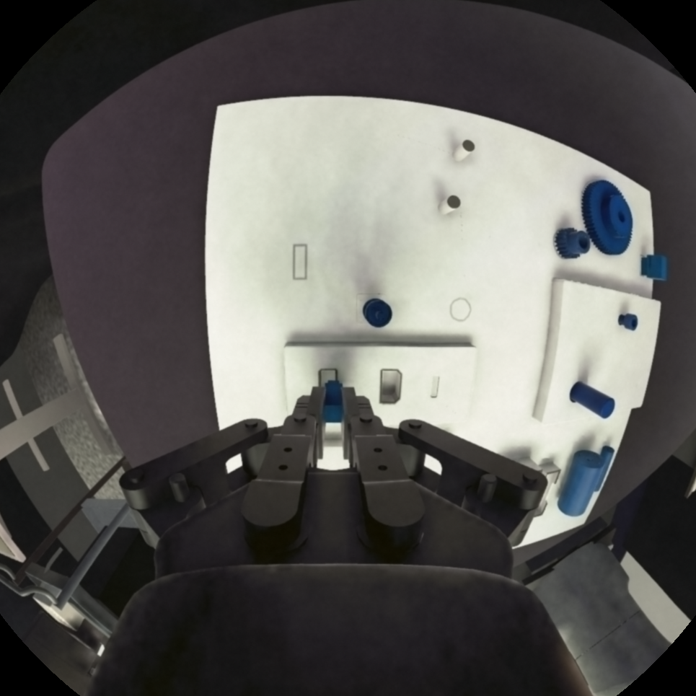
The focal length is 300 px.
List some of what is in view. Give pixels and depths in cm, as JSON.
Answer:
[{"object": "large blue cylinder", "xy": [580, 481], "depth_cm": 19.0}, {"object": "small blue gear", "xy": [575, 243], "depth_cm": 15.0}, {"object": "desk", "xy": [39, 417], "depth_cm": 72.2}]

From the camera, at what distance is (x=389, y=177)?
0.156 meters

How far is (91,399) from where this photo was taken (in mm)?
1043

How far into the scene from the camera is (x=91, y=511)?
0.692m

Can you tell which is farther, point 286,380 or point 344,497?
point 286,380

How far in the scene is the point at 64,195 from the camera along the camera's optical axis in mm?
144

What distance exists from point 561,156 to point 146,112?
31.2cm

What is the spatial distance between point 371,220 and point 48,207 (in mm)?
276

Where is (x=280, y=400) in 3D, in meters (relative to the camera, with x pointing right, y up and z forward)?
(-0.043, -0.033, 0.184)

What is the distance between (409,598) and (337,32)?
0.279 m

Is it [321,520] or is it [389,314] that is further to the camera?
[389,314]

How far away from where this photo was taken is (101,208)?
15.2cm

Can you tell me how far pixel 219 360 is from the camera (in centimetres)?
17.6

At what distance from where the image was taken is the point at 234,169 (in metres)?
0.150

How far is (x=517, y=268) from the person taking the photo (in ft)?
0.564

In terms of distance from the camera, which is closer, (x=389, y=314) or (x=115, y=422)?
(x=389, y=314)

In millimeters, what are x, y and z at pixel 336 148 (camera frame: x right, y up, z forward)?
(-7, 118, 151)

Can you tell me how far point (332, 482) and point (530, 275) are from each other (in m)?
0.182
